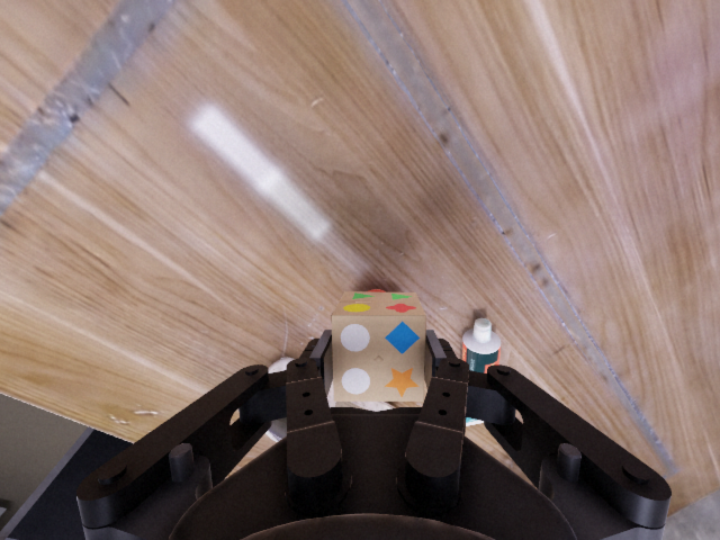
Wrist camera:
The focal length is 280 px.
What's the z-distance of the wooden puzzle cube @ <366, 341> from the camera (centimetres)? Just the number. 14.4
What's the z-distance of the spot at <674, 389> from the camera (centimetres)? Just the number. 40.6
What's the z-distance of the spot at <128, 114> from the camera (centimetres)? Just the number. 20.6
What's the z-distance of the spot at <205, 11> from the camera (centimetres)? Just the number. 18.6
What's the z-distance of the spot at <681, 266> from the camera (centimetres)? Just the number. 30.3
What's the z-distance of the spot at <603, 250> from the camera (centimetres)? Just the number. 28.4
